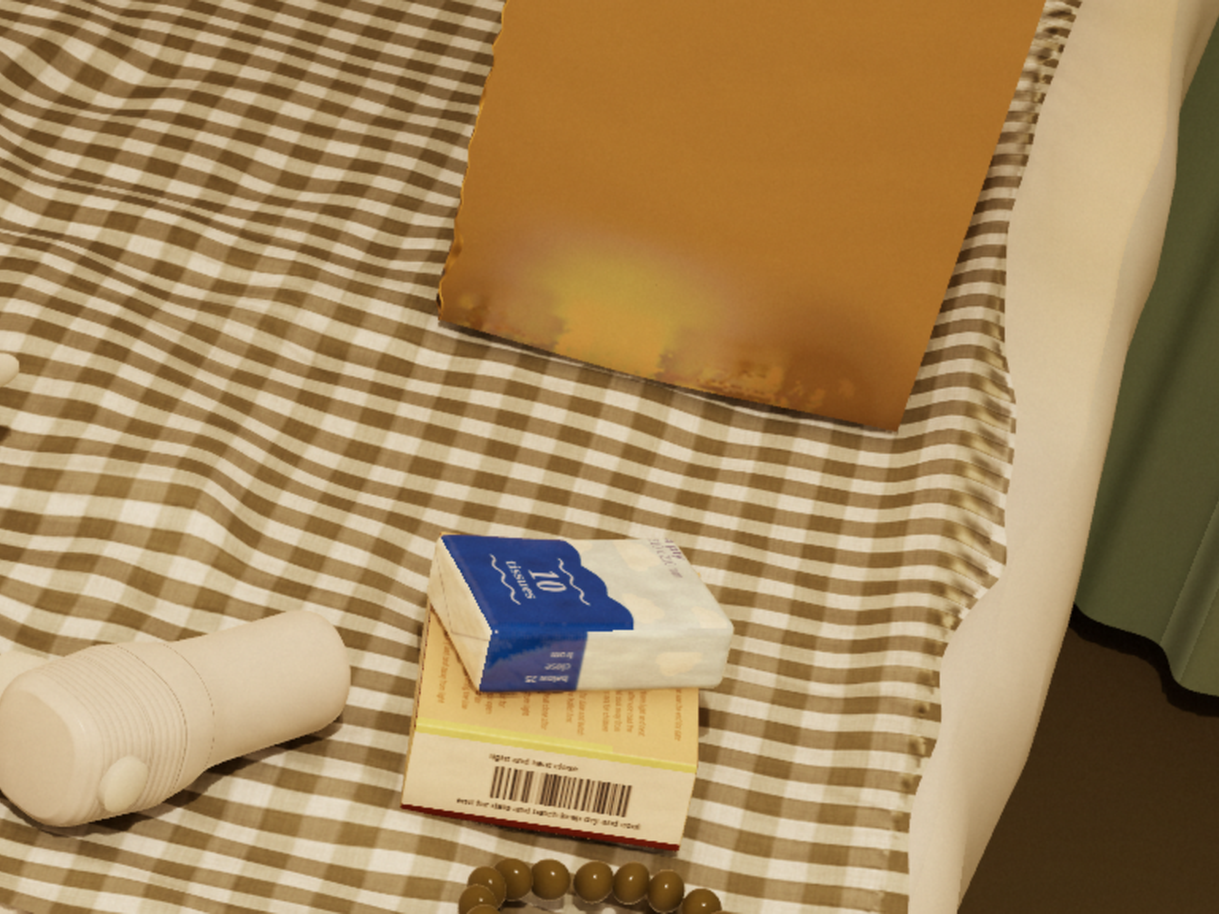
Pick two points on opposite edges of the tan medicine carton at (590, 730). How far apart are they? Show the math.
Real size ≈ 7.7 cm
Endpoints: (412, 704), (698, 746)
Size in pixels = √((698 − 412)² + (746 − 704)²) = 289 px
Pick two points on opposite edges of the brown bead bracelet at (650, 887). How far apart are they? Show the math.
Real size ≈ 3.8 cm
Endpoints: (574, 876), (718, 897)
Size in pixels = √((718 − 574)² + (897 − 876)²) = 146 px
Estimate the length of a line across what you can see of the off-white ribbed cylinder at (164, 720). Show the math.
Real size ≈ 4.0 cm
Endpoints: (154, 642), (175, 793)
Size in pixels = √((175 − 154)² + (793 − 642)²) = 152 px
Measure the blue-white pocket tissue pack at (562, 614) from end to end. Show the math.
Real size ≈ 7.9 cm
Endpoints: (436, 614), (725, 614)
Size in pixels = 725 − 436 = 289 px
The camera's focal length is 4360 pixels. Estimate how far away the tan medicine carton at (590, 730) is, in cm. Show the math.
Distance from the camera = focal length × real size ÷ size in pixels = 4360 × 7.7 ÷ 289 = 116.2 cm
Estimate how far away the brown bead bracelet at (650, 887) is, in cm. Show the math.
Distance from the camera = focal length × real size ÷ size in pixels = 4360 × 3.8 ÷ 146 = 113.5 cm
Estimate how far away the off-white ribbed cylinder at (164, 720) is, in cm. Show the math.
Distance from the camera = focal length × real size ÷ size in pixels = 4360 × 4.0 ÷ 152 = 114.7 cm
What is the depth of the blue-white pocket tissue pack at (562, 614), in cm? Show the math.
Distance from the camera = focal length × real size ÷ size in pixels = 4360 × 7.9 ÷ 289 = 119.2 cm
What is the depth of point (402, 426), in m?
1.355
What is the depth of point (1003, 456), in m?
1.401
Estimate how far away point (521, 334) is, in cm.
140.5
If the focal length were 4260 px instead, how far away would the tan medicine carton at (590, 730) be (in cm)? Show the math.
Distance from the camera = focal length × real size ÷ size in pixels = 4260 × 7.7 ÷ 289 = 113.5 cm
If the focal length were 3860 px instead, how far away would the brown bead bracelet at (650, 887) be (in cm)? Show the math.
Distance from the camera = focal length × real size ÷ size in pixels = 3860 × 3.8 ÷ 146 = 100.5 cm
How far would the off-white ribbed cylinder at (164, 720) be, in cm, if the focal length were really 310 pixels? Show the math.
Distance from the camera = focal length × real size ÷ size in pixels = 310 × 4.0 ÷ 152 = 8.2 cm
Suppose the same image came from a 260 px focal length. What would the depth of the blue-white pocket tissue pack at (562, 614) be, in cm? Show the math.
Distance from the camera = focal length × real size ÷ size in pixels = 260 × 7.9 ÷ 289 = 7.1 cm
